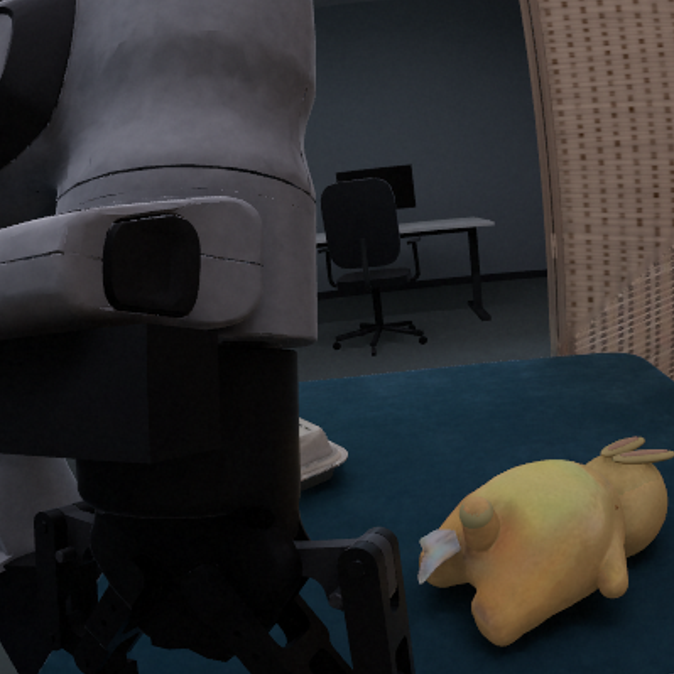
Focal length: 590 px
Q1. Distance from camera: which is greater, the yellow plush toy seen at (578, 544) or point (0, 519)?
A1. Point (0, 519).

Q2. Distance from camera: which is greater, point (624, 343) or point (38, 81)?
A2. Point (624, 343).

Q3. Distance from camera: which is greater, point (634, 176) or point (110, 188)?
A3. Point (634, 176).

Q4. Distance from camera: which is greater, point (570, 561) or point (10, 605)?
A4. Point (10, 605).

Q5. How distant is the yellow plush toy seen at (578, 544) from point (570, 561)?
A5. 12 mm.

